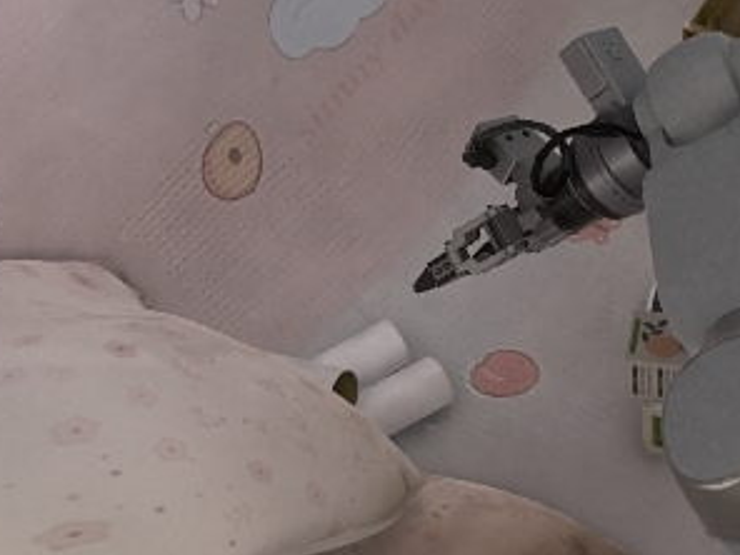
Between the white paper tube seen at (393, 408) and the spot at (596, 141), the one that lies farther from the camera is the white paper tube seen at (393, 408).
The spot at (236, 523) lies at roughly 1.32 m from the camera.
The segment joining the white paper tube seen at (393, 408) and the spot at (673, 146) has a length of 0.43 m.
From the lens, the spot at (548, 218) is about 1.40 m away.
The picture puts the spot at (638, 123) at a depth of 1.31 m.
The spot at (703, 38) is at a depth of 1.30 m.
The actual distance between the spot at (673, 93) and the spot at (638, 123) is close to 0.04 m.
The spot at (673, 146) is at a depth of 1.30 m.
